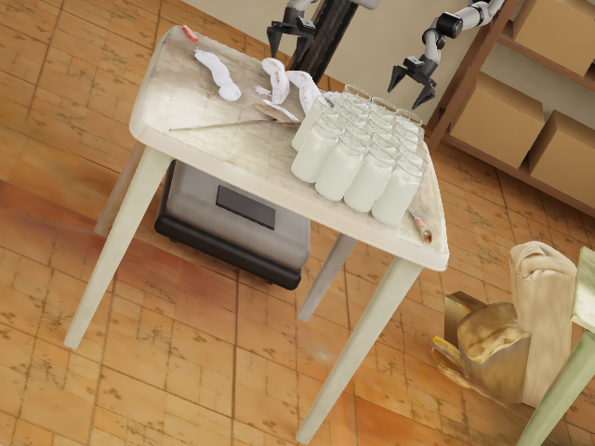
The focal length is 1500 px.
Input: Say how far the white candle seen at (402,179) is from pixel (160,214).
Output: Approximately 1.13 metres
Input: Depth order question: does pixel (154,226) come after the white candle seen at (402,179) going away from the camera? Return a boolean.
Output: True
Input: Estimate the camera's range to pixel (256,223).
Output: Approximately 4.63 metres
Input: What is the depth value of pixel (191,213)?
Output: Approximately 4.58 metres
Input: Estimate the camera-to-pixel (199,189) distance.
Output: Approximately 4.65 metres
